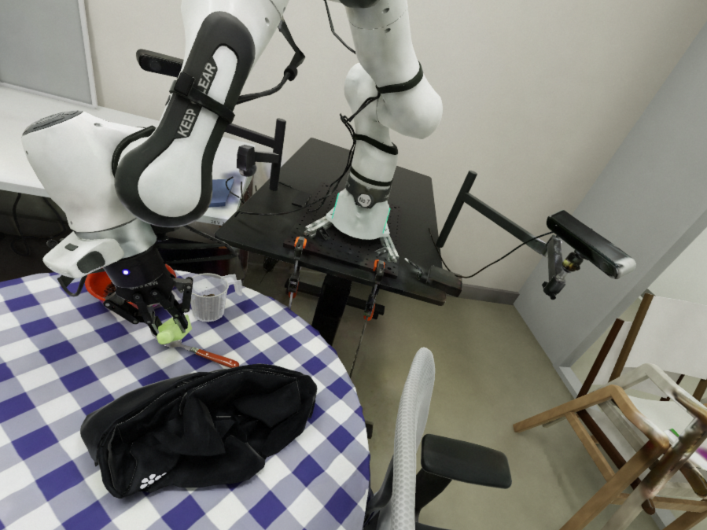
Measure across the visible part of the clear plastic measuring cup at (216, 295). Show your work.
Physical span ~ 10.8 cm
Edge pixels: (215, 320), (217, 274)
Span in pixels = sqrt((217 - 215)**2 + (320 - 274)**2) = 46 px
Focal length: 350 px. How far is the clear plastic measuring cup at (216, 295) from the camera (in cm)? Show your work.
Distance = focal length * physical span / span in pixels = 350 * 10.8 / 46 = 82.2 cm
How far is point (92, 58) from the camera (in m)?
1.414
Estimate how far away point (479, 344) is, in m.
2.261
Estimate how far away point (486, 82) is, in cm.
171.6
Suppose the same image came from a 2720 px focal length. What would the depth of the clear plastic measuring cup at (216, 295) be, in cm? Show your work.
Distance = focal length * physical span / span in pixels = 2720 * 10.8 / 46 = 638.6 cm
